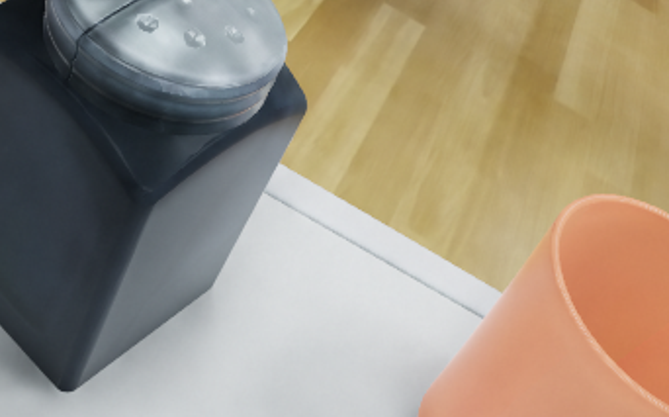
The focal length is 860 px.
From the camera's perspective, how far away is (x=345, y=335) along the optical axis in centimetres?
16.7

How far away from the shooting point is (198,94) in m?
0.100

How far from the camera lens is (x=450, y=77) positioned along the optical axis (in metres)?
0.447

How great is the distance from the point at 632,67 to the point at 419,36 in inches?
6.32

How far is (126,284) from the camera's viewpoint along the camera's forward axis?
0.387 feet

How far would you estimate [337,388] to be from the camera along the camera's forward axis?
15.9 cm

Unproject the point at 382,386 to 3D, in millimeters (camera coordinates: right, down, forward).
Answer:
(9, 33, 163)

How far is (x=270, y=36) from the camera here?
0.110 meters

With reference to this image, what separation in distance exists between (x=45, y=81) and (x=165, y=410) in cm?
6.3

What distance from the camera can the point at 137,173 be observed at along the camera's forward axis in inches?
4.02

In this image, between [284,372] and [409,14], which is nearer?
[284,372]

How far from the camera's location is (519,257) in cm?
38.1

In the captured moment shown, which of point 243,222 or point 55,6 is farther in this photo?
point 243,222

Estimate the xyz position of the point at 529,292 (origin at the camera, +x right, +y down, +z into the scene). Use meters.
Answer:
(0.029, 0.012, 0.128)

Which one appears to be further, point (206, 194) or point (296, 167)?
point (296, 167)

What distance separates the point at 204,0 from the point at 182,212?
28 mm

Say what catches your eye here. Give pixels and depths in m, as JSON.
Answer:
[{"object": "orange cup", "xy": [587, 406], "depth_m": 0.121}, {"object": "black square container", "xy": [155, 214], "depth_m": 0.107}]

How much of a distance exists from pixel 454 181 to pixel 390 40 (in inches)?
3.71
